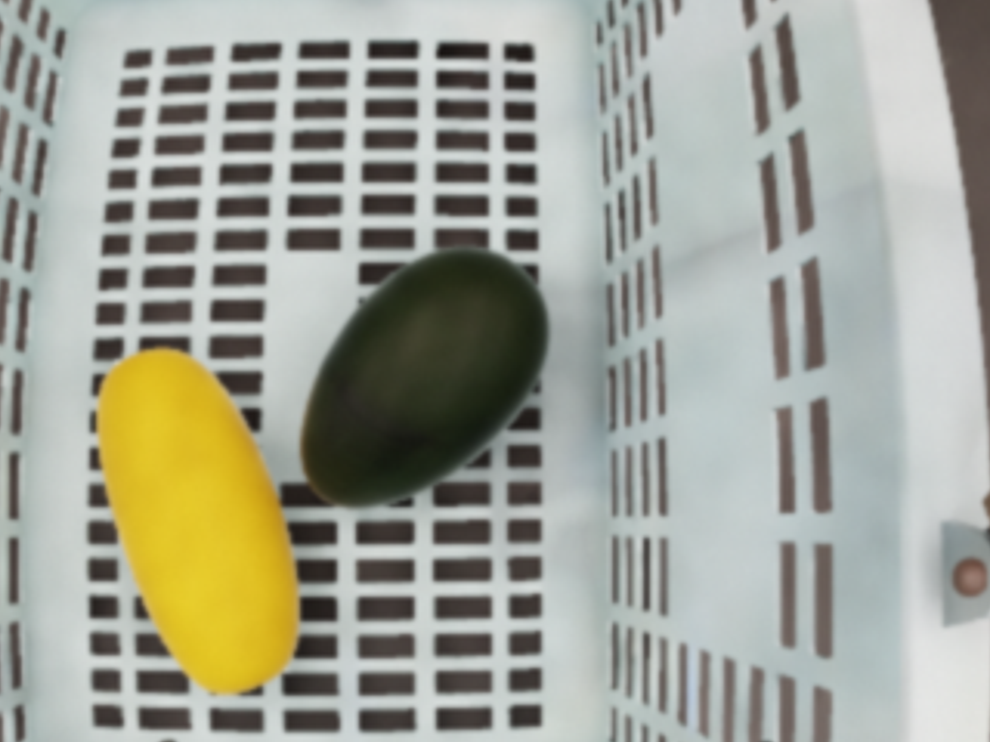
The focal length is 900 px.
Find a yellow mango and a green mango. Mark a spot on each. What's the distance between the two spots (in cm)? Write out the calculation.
Yellow mango: pixel (187, 551), depth ≈ 26.9 cm
Green mango: pixel (413, 350), depth ≈ 27.0 cm
Difference across the image ≈ 9.4 cm
Depth difference = 27.0 - 26.9 = 0.1 cm
Total distance = sqrt(difference across the image^2 + depth difference^2) = sqrt(9.4^2 + 0.1^2) = 9.4 cm
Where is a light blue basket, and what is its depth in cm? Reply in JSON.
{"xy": [889, 687], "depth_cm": 15.4}
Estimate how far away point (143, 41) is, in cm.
33.8
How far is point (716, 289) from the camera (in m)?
0.234
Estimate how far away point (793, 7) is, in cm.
18.4
